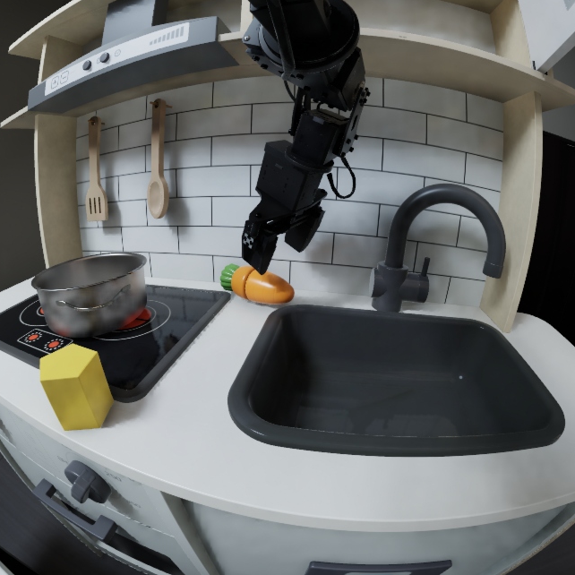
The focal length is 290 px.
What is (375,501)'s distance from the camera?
0.10 metres

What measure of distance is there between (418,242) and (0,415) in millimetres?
493

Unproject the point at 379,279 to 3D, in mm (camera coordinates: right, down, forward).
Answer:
(94, -8, 292)

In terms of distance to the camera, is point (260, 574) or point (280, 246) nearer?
point (260, 574)

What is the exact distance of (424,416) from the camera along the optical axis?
0.763 feet

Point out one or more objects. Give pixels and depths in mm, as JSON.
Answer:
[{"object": "tap spout", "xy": [397, 257], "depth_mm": 285}, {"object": "carrot", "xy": [278, 287], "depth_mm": 286}, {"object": "yellow block", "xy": [64, 378], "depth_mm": 115}, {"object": "pot", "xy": [91, 279], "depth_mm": 289}, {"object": "wooden slotted spatula", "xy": [98, 198], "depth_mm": 333}]

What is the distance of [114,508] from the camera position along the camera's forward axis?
173mm

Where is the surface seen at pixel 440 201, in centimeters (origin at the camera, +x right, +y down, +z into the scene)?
(14.8, -8.3, 25.1)

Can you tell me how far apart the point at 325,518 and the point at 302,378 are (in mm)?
190

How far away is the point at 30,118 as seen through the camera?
0.26 meters

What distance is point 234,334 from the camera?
24.9cm

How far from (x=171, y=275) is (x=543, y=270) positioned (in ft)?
4.27

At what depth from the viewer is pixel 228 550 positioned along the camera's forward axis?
0.16m

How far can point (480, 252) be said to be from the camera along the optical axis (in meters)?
0.30

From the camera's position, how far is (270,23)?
8.4 cm

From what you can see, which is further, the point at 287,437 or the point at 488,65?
the point at 488,65

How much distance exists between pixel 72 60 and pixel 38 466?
1.822ft

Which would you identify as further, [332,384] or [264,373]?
[332,384]
